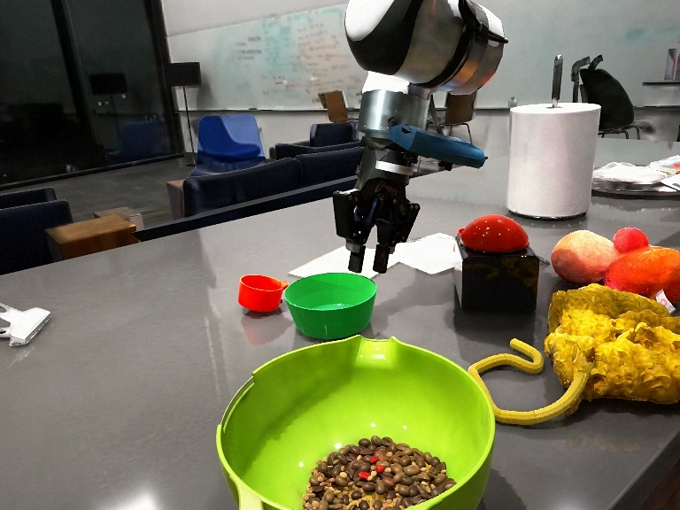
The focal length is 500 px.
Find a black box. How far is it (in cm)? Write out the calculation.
Position in the image: (507, 270)
Opposite edges: (497, 214), (497, 310)
Apparent size = 310 − 214 = 96 px
True size ≈ 12.8 cm
Depth = focal length × true size / apparent size = 500 × 12.8 / 96 = 66.7 cm
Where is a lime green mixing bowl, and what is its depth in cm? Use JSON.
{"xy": [384, 390], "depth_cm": 43.5}
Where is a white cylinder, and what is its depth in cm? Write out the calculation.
Position in the image: (552, 181)
Opposite edges: (550, 217), (555, 108)
Apparent size = √((555 − 550)² + (217 − 108)²) = 109 px
True size ≈ 21.1 cm
Depth = focal length × true size / apparent size = 500 × 21.1 / 109 = 96.8 cm
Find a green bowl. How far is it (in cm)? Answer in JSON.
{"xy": [319, 303], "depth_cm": 70.0}
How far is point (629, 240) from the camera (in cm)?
65.8
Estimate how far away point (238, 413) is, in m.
0.371
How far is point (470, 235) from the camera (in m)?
0.664
